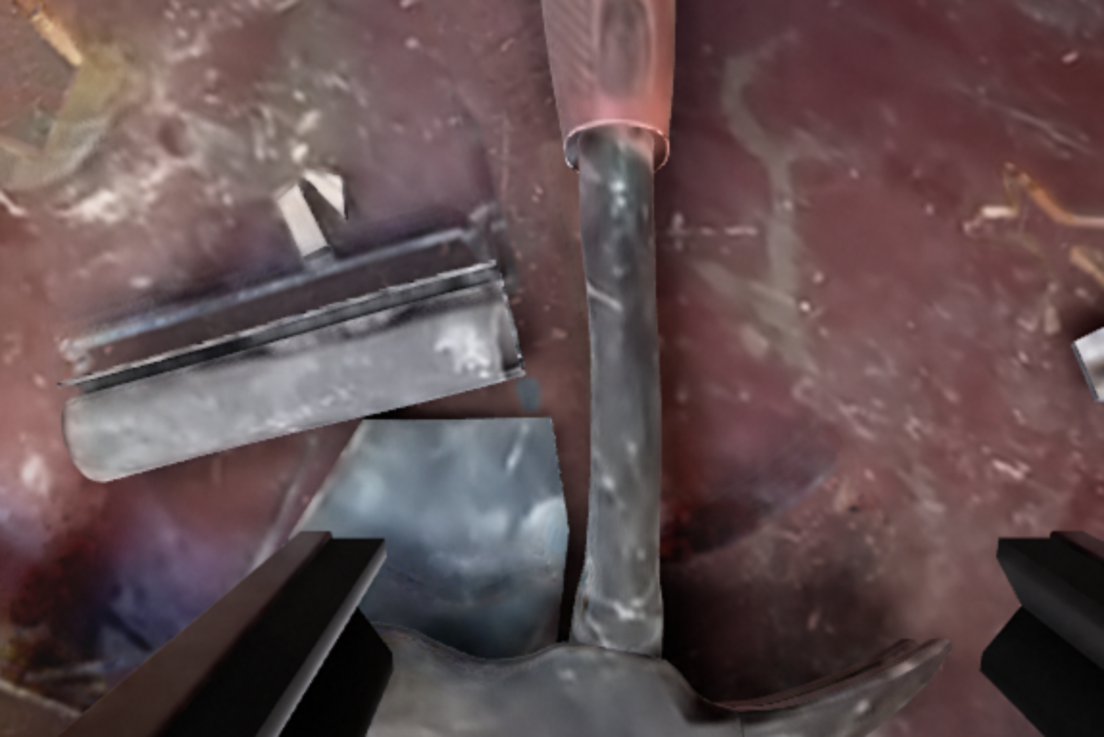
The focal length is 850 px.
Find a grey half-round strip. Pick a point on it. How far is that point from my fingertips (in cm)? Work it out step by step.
Where the fingertips would meet: pixel (677, 569), depth ≈ 13.3 cm
Grey half-round strip: pixel (247, 380), depth ≈ 19.9 cm
Forward = object depth - fingertip depth = 19.9 - 13.3 = 6.6 cm
Right of the fingertips ≈ -9.2 cm
Down from the fingertips ≈ -3.8 cm
Straight-line distance = sqrt(forward^2 + right^2 + down^2) = sqrt(6.6^2 + (-9.2)^2 + (-3.8)^2) = 11.9 cm
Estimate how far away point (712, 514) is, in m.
0.21
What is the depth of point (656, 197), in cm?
22.3
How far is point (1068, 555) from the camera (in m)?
0.11
